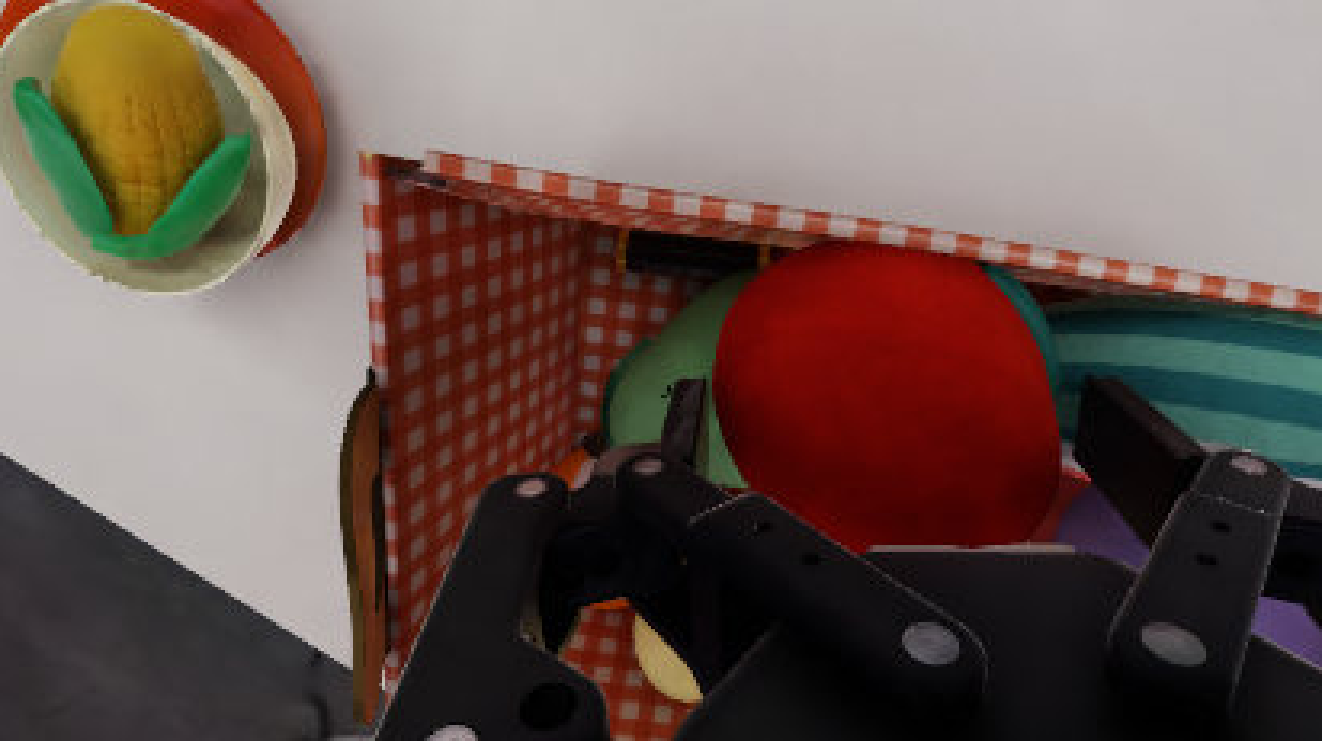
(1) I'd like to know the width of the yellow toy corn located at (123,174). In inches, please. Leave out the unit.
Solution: 1.9
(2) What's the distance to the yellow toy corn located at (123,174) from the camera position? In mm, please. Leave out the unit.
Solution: 190
